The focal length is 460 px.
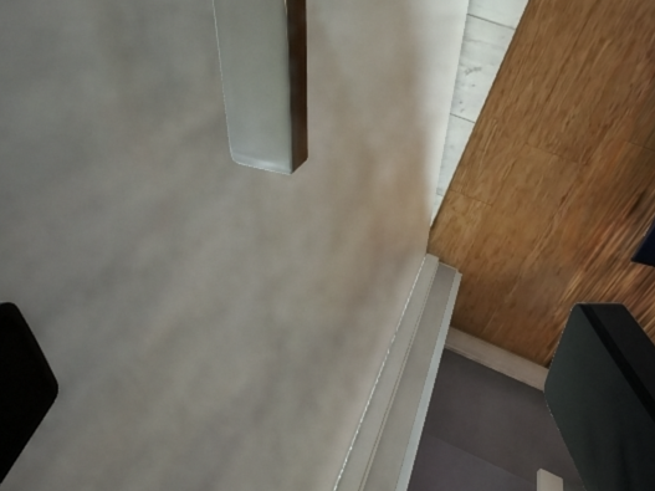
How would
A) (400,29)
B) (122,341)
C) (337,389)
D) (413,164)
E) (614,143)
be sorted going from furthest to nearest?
(614,143)
(413,164)
(337,389)
(400,29)
(122,341)

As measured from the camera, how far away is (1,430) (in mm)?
70

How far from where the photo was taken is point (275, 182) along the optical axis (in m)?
0.276

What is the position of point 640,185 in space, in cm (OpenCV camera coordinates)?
(67.5, -12.9, 95.3)

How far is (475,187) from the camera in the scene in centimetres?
109.6

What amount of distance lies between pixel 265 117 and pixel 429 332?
962 mm

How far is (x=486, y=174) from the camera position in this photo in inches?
42.14

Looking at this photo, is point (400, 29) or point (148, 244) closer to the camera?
point (148, 244)

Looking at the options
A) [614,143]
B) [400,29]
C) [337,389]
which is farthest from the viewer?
[614,143]

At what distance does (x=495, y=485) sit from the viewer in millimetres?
979

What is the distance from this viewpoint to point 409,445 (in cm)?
80.5

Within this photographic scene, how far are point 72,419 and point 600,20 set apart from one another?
3.362 ft

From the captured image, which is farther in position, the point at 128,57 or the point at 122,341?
the point at 122,341

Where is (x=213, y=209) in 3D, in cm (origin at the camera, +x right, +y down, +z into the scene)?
(-5.4, -1.7, 22.1)

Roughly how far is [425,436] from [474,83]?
800 mm

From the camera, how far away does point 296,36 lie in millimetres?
120

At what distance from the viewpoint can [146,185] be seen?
17.5 centimetres

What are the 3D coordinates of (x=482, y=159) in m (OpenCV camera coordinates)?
(0.365, -0.201, 1.056)

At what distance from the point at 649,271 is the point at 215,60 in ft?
3.843

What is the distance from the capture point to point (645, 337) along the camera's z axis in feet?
0.199

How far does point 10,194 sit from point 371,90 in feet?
1.114

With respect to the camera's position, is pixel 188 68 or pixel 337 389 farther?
pixel 337 389
